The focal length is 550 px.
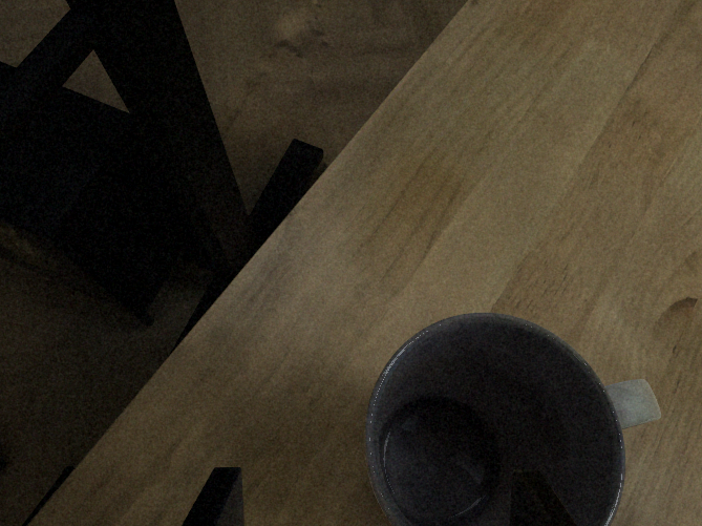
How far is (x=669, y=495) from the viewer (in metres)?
0.287

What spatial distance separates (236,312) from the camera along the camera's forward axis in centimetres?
32.3

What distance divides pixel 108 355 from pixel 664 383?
923 millimetres

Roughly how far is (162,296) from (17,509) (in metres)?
0.404

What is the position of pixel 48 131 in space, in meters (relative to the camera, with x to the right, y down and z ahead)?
(-0.376, -0.164, 0.699)

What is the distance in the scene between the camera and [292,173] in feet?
3.498

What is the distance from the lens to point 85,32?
0.420 meters

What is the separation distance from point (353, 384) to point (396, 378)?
0.117 metres

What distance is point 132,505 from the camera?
0.923 feet

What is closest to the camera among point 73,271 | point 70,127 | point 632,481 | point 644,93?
point 632,481

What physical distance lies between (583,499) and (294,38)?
4.220 ft

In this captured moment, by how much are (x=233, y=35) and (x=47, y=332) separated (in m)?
0.766

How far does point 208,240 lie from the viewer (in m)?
0.819

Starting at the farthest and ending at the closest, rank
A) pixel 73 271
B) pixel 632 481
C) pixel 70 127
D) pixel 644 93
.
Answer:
pixel 73 271
pixel 70 127
pixel 644 93
pixel 632 481

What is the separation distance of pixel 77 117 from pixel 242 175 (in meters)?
0.455

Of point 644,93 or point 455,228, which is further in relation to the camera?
point 644,93

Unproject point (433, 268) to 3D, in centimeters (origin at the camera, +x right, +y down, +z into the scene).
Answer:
(5.1, 0.3, 33.6)

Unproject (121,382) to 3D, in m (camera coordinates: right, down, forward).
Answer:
(-0.402, 0.210, 0.976)

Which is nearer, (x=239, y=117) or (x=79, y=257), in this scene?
(x=79, y=257)

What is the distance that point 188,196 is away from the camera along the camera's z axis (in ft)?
2.259

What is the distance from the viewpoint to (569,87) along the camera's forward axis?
0.394 m

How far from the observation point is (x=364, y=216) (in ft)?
1.146

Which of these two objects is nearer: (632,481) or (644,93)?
(632,481)
